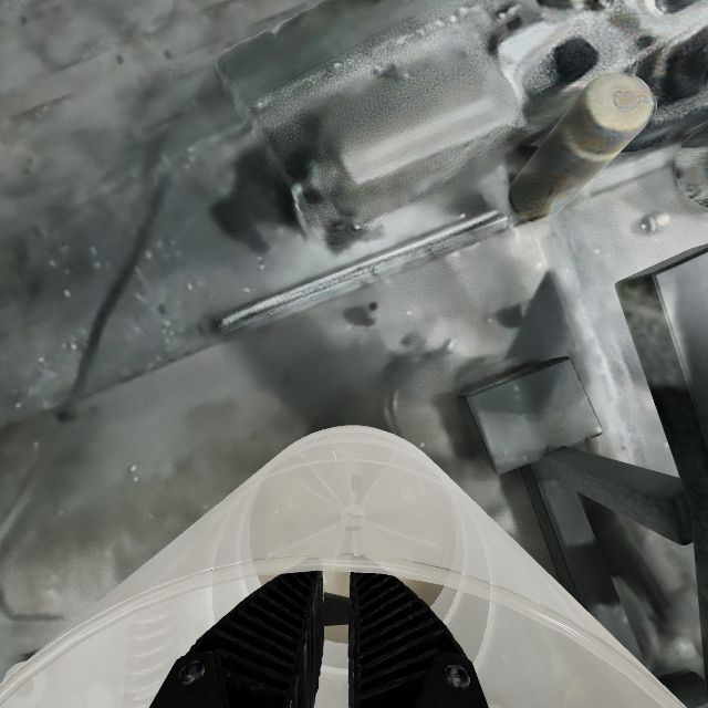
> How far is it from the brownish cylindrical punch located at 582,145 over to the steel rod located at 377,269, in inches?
~4.7 inches
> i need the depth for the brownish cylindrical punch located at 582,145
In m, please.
Around 0.161 meters.
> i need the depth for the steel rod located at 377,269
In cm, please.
It's roughly 20.4 centimeters from the lens.
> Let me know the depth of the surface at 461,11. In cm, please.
I'd estimate 20.2 centimeters.
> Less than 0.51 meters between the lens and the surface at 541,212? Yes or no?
yes
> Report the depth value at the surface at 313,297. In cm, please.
Depth: 20.5 centimeters.
